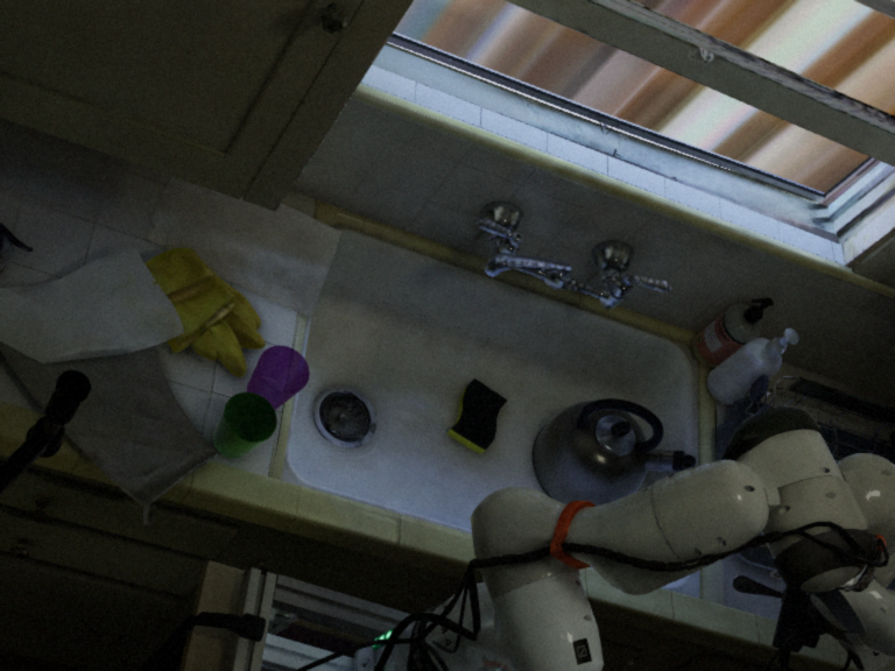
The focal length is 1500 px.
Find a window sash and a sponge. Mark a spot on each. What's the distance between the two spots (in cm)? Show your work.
Window sash: at (643, 27), depth ~ 212.6 cm
Sponge: at (483, 403), depth ~ 256.7 cm
Offset in the image plane ~ 59.5 cm
Depth offset = 256.7 - 212.6 = 44.1 cm
Distance = sqrt(offset in the image plane**2 + depth offset**2) = sqrt(59.5**2 + 44.1**2) = 74.1 cm
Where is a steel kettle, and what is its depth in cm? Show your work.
Location: (586, 467)
Edges: (532, 451), (658, 451)
Size in the image = 658 - 532 = 126 px
True size ~ 21.4 cm
Depth = focal length * true size / size in the image = 1500 * 21.4 / 126 = 254.8 cm
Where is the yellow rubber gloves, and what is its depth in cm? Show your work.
Location: (192, 281)
Edges: (146, 267), (244, 356)
Size in the image = sqrt((244 - 146)**2 + (356 - 267)**2) = 132 px
True size ~ 19.0 cm
Depth = focal length * true size / size in the image = 1500 * 19.0 / 132 = 215.9 cm
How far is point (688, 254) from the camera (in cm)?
246.6
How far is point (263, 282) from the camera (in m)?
2.292
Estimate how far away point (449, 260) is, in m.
2.498
